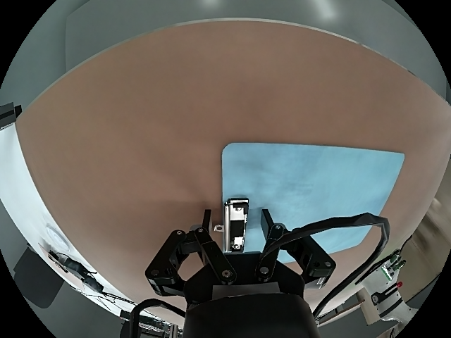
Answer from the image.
Operator: How far must the end effector travel sideways and vertically to aim directly at point (184, 270)?
Robot: 9.3 cm left and 15.7 cm down.
Operator: How far must the end effector travel sideways and vertically to aim directly at point (109, 260)?
Robot: 28.0 cm left and 17.1 cm down.
Operator: How far must the end effector travel sideways and vertically to aim directly at point (121, 261)?
Robot: 23.9 cm left and 16.2 cm down.
Operator: If the gripper moves 2 cm in the direction it points, is it still short of point (109, 260), or not?
Robot: Yes.
Operator: Approach-axis distance from fingertips to point (184, 270), please.
Robot: About 3.2 cm.
